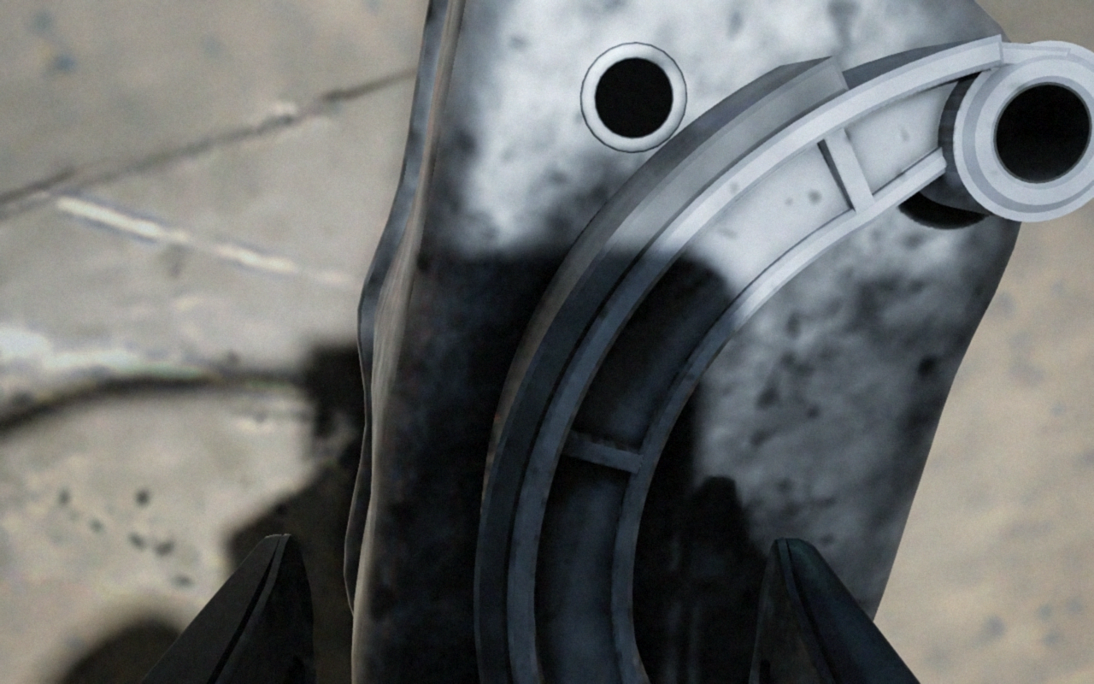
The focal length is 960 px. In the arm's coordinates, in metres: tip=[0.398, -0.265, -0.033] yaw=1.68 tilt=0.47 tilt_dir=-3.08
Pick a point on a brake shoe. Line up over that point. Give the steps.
Brake shoe: at (663, 324)
Going straight down, the gripper lands at: (527, 556)
Error right in the picture ~ 0.017 m
Error up in the picture ~ 0.026 m
Picture right, in the arm's axes = (cos(yaw), sin(yaw)) = (cos(1.68), sin(1.68)) = (-0.109, 0.994)
Picture up, in the arm's axes = (-sin(yaw), cos(yaw)) = (-0.994, -0.109)
Move = error right * picture right + error up * picture up = 0.017 * (-0.109, 0.994) + 0.026 * (-0.994, -0.109) = (-0.028, 0.014) m
Goal = tip + move = (0.398, -0.265) + (-0.028, 0.014) = (0.370, -0.251) m
Distance to move = sqrt((-0.028)**2 + 0.014**2) = 0.031 m
Lined up before moving (within 0.02 m)? 0.031 >= 0.02, so no
